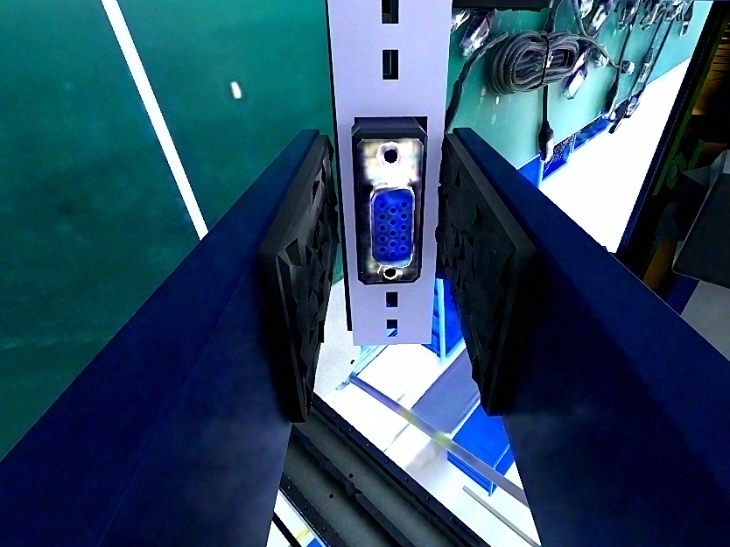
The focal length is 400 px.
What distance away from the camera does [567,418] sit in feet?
0.106

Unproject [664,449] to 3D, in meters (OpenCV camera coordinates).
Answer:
(0.017, 0.010, 0.021)

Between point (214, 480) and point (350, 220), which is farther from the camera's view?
point (350, 220)

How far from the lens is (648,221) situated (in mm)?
130

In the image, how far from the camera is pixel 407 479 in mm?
572

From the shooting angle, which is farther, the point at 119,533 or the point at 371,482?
the point at 371,482

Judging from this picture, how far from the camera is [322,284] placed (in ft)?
0.216

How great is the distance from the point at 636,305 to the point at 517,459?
26mm

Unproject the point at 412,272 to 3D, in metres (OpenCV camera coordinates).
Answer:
(0.011, 0.000, 0.086)

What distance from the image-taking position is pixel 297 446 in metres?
0.676

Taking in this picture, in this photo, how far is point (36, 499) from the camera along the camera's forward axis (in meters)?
0.019

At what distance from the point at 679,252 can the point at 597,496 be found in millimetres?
80

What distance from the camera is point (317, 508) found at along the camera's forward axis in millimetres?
591

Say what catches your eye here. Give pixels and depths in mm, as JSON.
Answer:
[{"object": "black cable", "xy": [494, 39], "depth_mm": 202}]

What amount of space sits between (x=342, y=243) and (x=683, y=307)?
0.106m

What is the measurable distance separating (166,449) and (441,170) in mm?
71

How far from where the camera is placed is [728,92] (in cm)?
9.9

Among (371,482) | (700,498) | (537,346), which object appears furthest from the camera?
(371,482)
